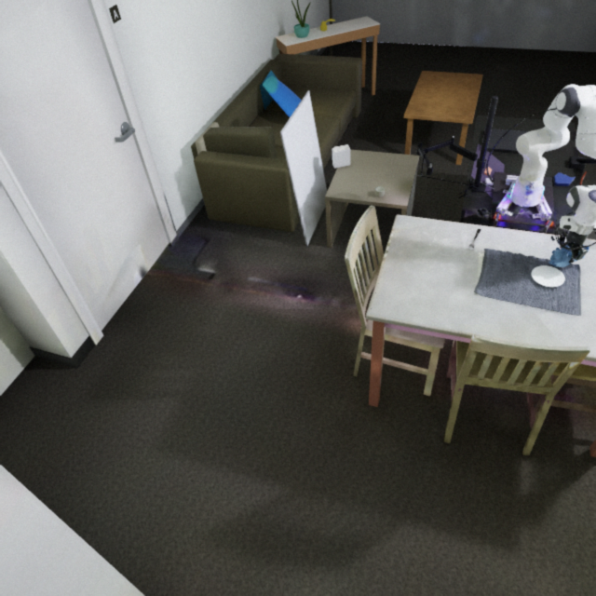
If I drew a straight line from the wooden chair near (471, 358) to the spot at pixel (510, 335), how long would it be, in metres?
Approximately 0.19 m
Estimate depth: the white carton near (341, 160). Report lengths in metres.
Approximately 3.54 m
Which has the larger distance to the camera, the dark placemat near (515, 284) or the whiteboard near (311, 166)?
The whiteboard
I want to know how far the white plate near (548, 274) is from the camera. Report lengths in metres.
Approximately 2.25 m
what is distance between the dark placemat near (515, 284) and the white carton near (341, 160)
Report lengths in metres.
Approximately 1.73 m
